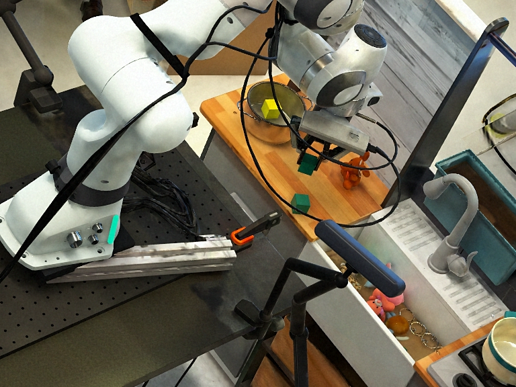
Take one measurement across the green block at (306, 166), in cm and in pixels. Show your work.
Real size ~ 4.1 cm
Edges: (304, 173), (311, 154)
Apparent size = sqrt((311 - 304)**2 + (173 - 154)**2) = 20 px
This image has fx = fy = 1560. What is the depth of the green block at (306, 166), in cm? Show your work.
Depth = focal length * real size / apparent size = 1560 * 4.1 / 20 = 319.8 cm
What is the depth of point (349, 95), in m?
2.84
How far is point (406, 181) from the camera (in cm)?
316.0
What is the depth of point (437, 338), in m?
3.13
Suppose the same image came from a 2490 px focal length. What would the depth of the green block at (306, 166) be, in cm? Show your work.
Depth = focal length * real size / apparent size = 2490 * 4.1 / 20 = 510.4 cm
